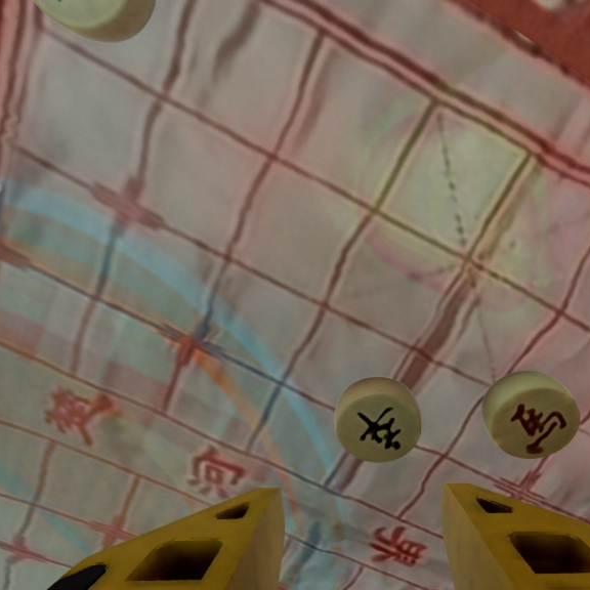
**Question:** For my lab report, what is the width of the red horse chess disc?
a: 4 cm
b: 3 cm
**Answer:** b: 3 cm

**Question:** Checking: how far is the red horse chess disc from my camera right now?
a: 4 cm
b: 11 cm
c: 3 cm
d: 7 cm
**Answer:** b: 11 cm

